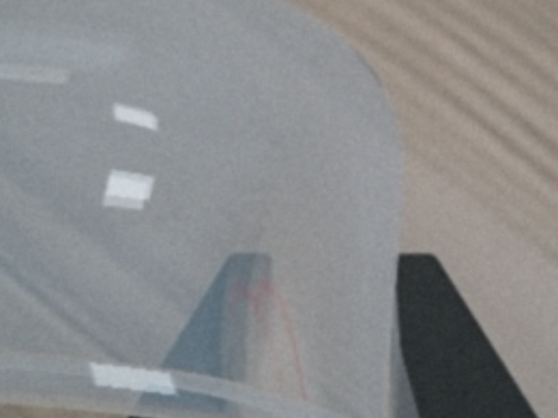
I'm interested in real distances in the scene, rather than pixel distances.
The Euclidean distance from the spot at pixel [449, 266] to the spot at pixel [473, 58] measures 0.05 metres.
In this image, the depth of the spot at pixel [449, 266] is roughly 0.24 metres.
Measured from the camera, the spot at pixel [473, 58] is 0.27 metres away.
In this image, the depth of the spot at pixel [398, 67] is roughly 0.26 metres.
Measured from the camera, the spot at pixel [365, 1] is 0.27 metres away.
